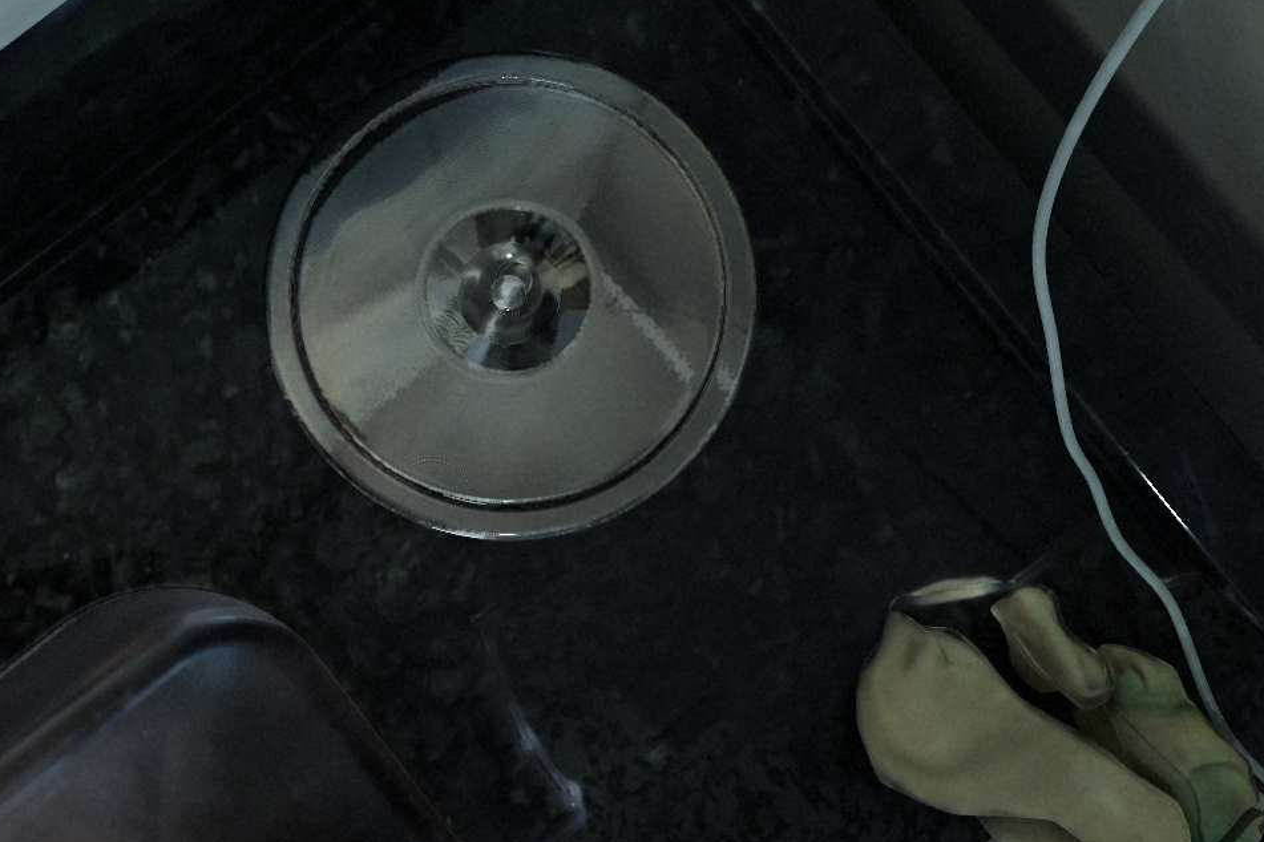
[request] Ranking the cream cloth at (1119, 817) and the round metal lid at (495, 268) by distance from the camera, which comes out farther? Use a full sentence.
[reply] Ranking the cream cloth at (1119, 817) and the round metal lid at (495, 268) by depth, the farther comes out as the round metal lid.
[request] Say how far the cream cloth at (1119, 817) is from the round metal lid at (495, 268). Round it. Use a full sentence.
[reply] The real-world distance between the cream cloth at (1119, 817) and the round metal lid at (495, 268) is approximately 14 inches.
[request] Edge to edge, how wide is the round metal lid at (495, 268)? Round it. Use a full sentence.
[reply] The round metal lid at (495, 268) is approximately 8 inches in width.
